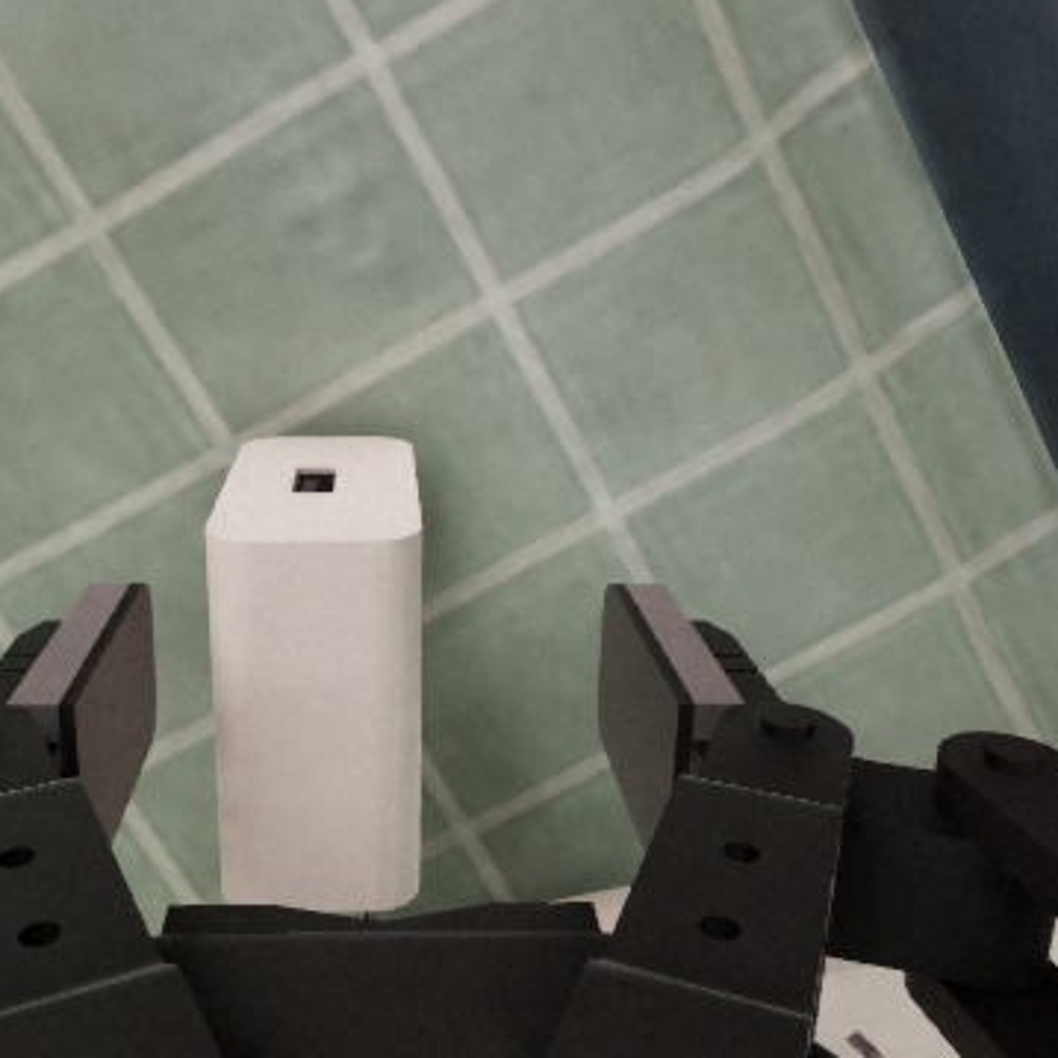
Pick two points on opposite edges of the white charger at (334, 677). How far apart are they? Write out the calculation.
Real size ≈ 2.5 cm
Endpoints: (212, 677), (421, 677)
Size in the image = 421 − 212 = 209 px
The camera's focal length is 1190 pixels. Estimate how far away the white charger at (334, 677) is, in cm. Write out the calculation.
Depth = focal length × real size ÷ size in the image = 1190 × 2.5 ÷ 209 = 14.2 cm
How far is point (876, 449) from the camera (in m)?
0.19
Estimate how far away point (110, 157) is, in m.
0.17
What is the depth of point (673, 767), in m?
0.12
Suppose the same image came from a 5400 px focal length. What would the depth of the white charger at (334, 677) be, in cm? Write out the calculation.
Depth = focal length × real size ÷ size in the image = 5400 × 2.5 ÷ 209 = 64.6 cm
